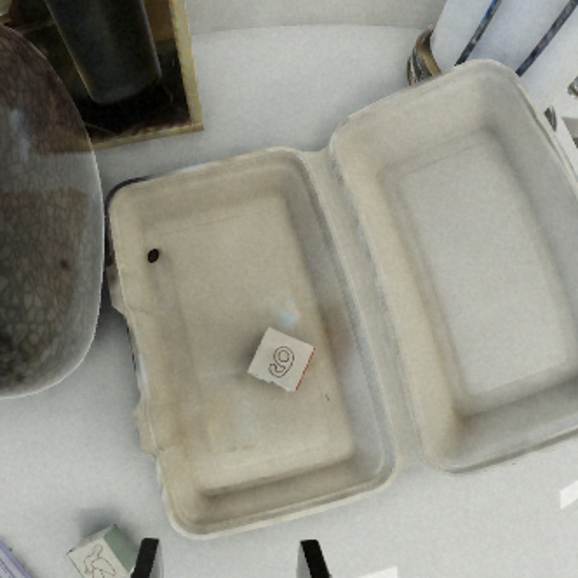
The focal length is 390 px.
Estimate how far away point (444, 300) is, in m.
0.242
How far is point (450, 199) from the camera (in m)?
0.246
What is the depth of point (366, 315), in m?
0.226
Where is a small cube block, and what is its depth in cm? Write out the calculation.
Pixel: (282, 350)
Edges: (258, 349), (305, 370)
Size in pixels = √((305 - 258)² + (370 - 349)²) = 51 px
Actual size ≈ 3.0 cm
Distance from the camera = focal length · actual size / size in pixels = 390 · 3.0 / 51 = 22.9 cm
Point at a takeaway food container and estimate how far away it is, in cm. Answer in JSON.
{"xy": [457, 183], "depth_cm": 24.4}
